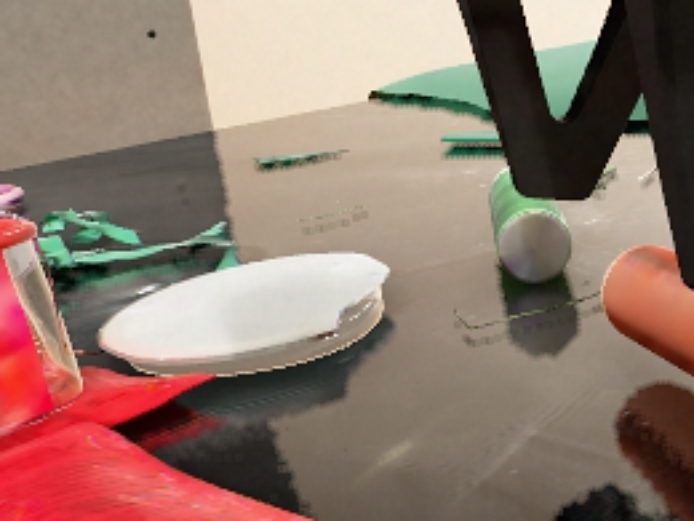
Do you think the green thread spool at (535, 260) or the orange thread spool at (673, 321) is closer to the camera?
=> The orange thread spool is closer to the camera.
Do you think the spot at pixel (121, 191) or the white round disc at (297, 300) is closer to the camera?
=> The white round disc at (297, 300) is closer to the camera.
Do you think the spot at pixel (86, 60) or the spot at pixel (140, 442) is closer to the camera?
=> The spot at pixel (140, 442) is closer to the camera.
